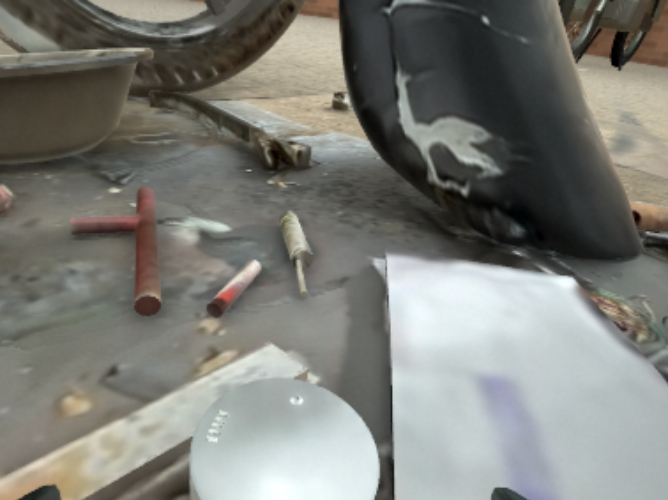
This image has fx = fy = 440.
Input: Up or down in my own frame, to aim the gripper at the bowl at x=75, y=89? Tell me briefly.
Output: Shift up.
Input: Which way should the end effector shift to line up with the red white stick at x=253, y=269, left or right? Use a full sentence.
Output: Relative to the end effector, the red white stick falls on the left.
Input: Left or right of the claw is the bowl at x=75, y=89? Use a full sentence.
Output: With respect to the fingers, the bowl at x=75, y=89 is located on the left.
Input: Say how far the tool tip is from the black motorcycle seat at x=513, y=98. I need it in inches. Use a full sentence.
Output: Measured at the fingertips, my distance to the black motorcycle seat at x=513, y=98 is 13.2 inches.
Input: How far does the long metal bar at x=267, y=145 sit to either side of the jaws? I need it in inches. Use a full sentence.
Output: Measured left/right from the fingertips, the long metal bar at x=267, y=145 sits 0.6 inches to the left.
